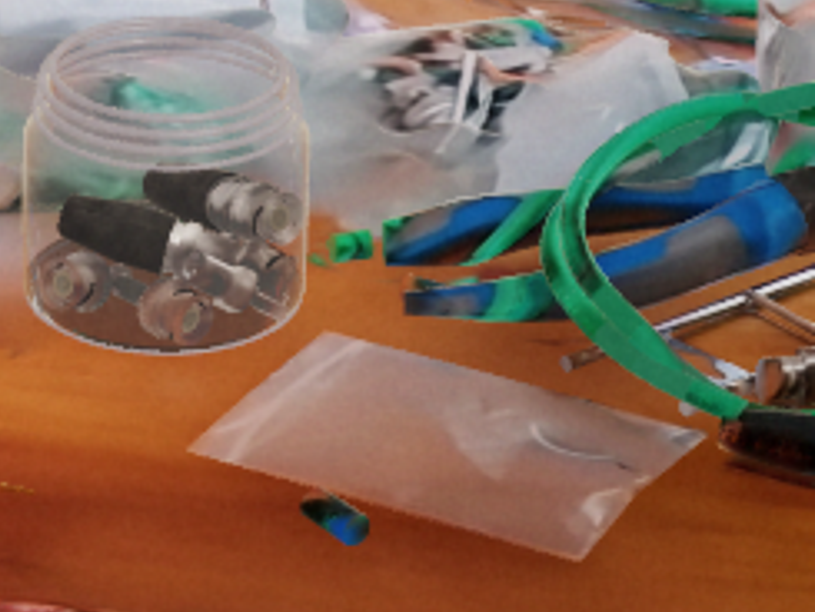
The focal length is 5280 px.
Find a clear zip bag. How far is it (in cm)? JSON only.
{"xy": [500, 444], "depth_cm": 124.2}
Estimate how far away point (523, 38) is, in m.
1.394
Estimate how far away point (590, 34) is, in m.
1.392
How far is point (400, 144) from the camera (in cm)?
135.9
